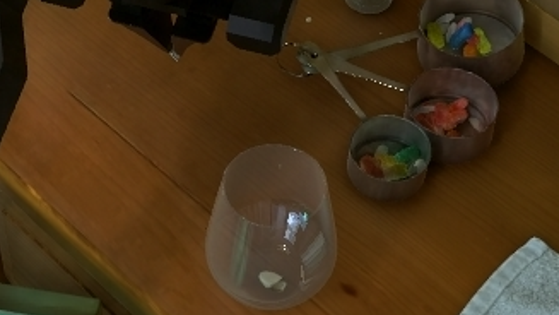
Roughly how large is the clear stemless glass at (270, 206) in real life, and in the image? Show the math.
Real size: about 11.1 cm
Edge pixels: (270, 143), (270, 309)
Size in the image = 309 - 143 = 166 px
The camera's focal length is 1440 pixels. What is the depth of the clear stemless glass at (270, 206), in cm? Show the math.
Distance = focal length * real size / size in the image = 1440 * 11.1 / 166 = 96.3 cm
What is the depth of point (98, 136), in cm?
110.2
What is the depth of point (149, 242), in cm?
103.8
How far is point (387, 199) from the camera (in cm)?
106.8
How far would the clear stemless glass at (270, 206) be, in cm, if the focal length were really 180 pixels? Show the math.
Distance = focal length * real size / size in the image = 180 * 11.1 / 166 = 12.0 cm
